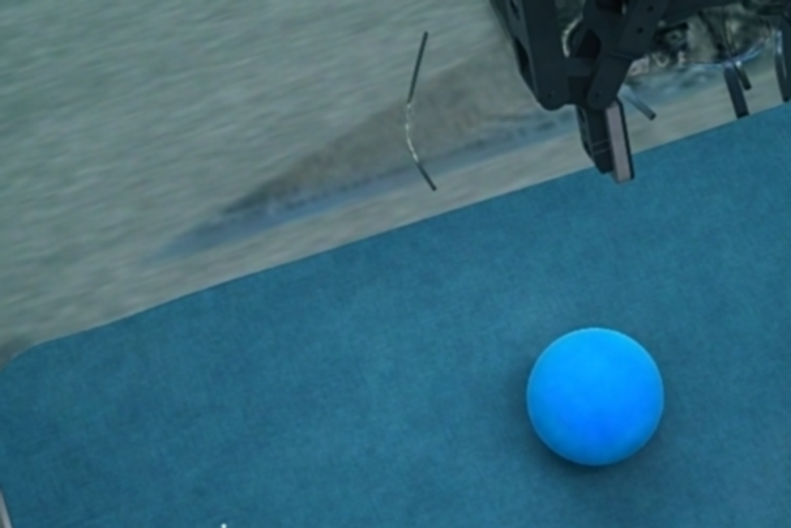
In reality, the blue ball is 6.2 centimetres wide.
